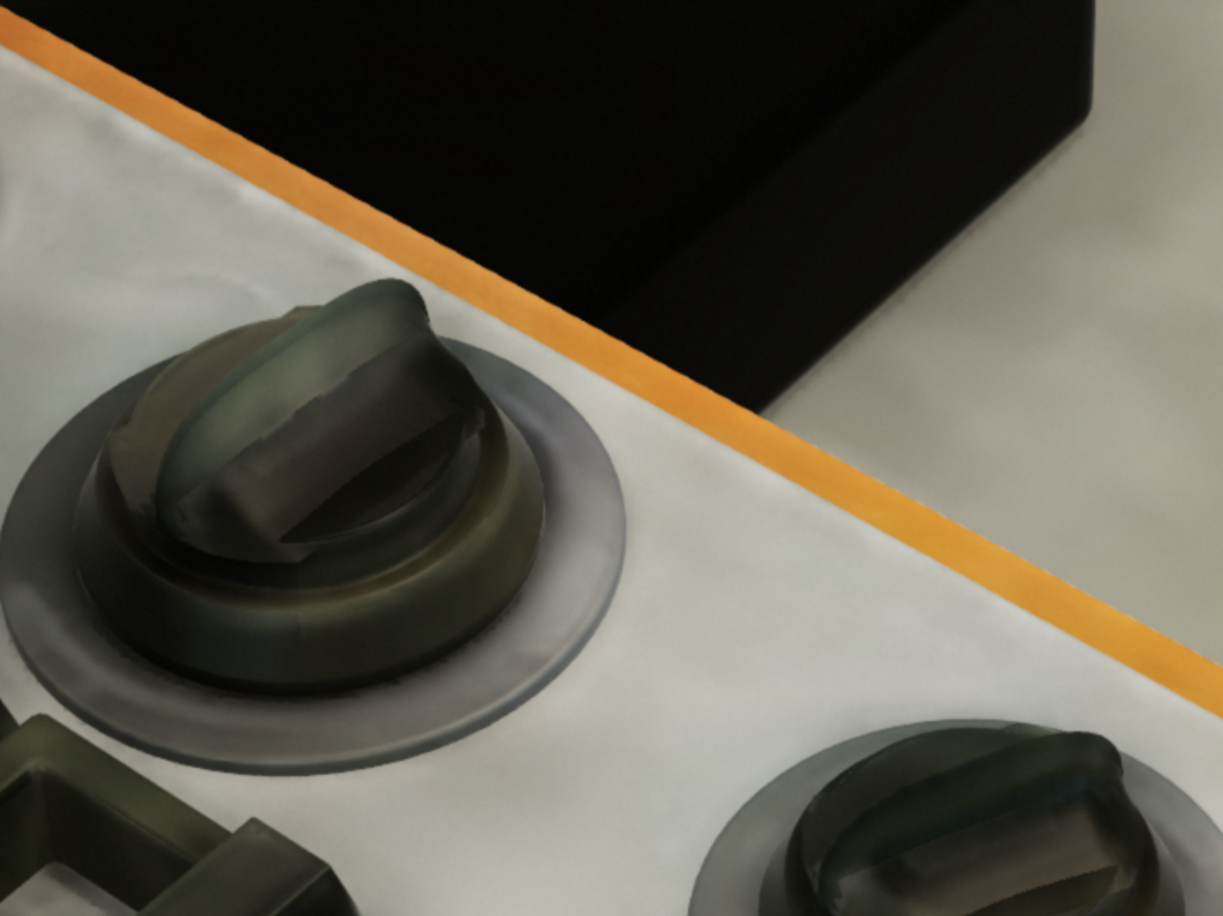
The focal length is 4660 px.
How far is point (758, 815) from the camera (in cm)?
41.9
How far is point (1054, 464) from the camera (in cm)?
129.3
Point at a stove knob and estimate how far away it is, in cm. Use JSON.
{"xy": [216, 566], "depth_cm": 42.7}
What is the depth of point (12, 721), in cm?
42.4
